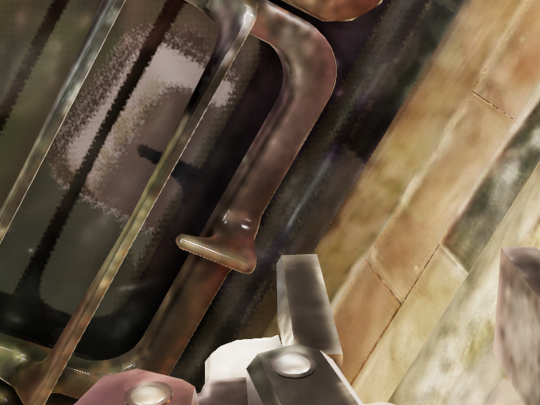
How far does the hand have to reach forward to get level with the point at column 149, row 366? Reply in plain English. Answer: The point at column 149, row 366 is 26.6 cm ahead.
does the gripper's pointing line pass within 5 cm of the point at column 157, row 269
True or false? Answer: False
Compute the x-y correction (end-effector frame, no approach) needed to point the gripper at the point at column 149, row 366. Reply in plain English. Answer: 6.4 cm left and 15.5 cm down should do it.
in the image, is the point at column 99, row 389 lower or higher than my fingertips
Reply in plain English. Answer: In the image, the point at column 99, row 389 appears lower than the fingertips.
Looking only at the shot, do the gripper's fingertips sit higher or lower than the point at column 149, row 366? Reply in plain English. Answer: In the shot, the gripper's fingertips appear higher than the point at column 149, row 366.
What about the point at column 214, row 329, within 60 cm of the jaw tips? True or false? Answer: True
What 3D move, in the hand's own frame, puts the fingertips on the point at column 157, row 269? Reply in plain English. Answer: In the gripper's own frame, the offset from the fingertips to the point at column 157, row 269 is 6.1 cm left, 11.5 cm down and 29.0 cm forward.
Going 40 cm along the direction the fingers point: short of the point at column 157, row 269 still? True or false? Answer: False
